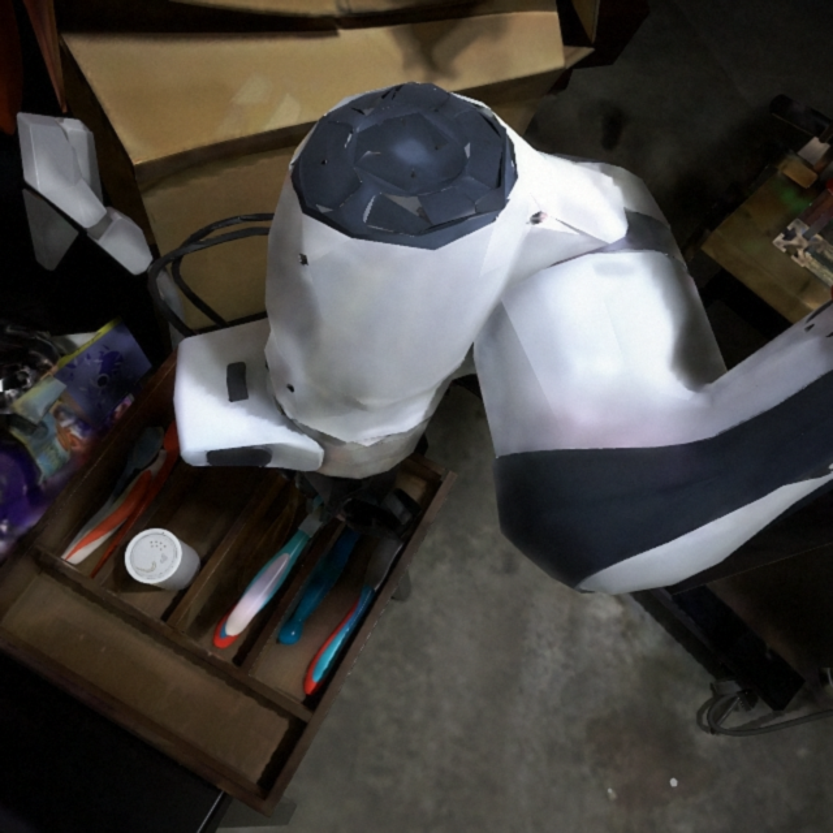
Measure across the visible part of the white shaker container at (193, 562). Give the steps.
True size ≈ 3.8 cm
Edges: (167, 589), (193, 549)
Apparent size = √((193 − 167)² + (589 − 549)²) = 48 px
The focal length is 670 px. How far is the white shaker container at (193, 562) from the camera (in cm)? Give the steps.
Distance = focal length × true size ÷ apparent size = 670 × 3.8 ÷ 48 = 53.0 cm
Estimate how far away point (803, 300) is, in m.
0.628
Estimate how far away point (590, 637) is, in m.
1.296
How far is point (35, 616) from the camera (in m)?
0.579
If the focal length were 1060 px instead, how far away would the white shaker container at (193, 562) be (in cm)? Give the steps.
Distance = focal length × true size ÷ apparent size = 1060 × 3.8 ÷ 48 = 83.9 cm
